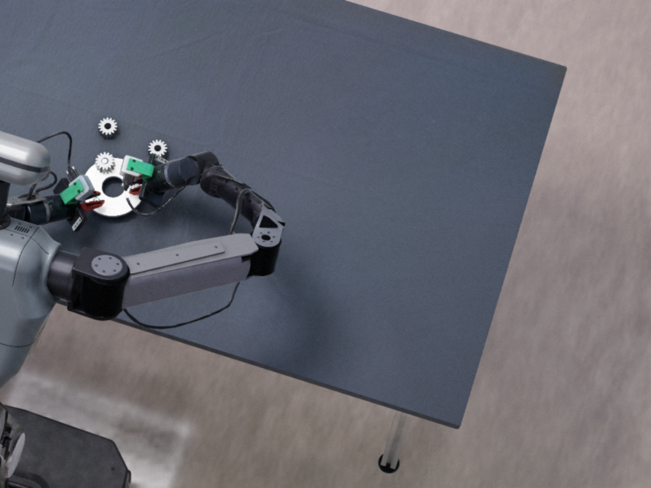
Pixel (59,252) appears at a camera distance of 13 ft.
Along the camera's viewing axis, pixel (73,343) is 17 ft out.
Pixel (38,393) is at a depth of 17 ft.
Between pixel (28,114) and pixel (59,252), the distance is 2 ft.
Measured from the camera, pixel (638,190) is 18 ft away.
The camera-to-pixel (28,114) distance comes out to 15 ft.
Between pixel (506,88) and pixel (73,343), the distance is 5 ft.
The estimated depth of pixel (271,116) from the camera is 15 ft.
